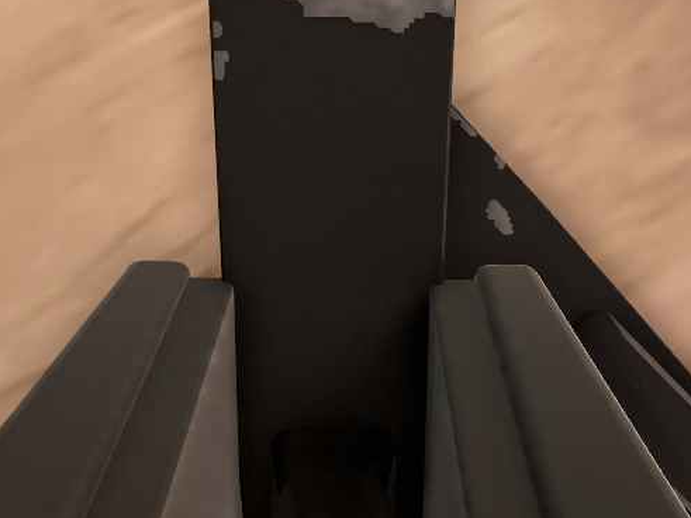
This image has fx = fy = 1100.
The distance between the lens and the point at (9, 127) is one hundred millimetres.
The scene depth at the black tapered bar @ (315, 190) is sixty-nine millimetres.
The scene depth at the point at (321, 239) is seventy millimetres.
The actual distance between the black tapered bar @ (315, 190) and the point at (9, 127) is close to forty-two millimetres.
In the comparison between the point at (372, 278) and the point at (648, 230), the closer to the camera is the point at (372, 278).
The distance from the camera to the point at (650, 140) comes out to one hundred five millimetres.
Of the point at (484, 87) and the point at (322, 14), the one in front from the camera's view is the point at (322, 14).
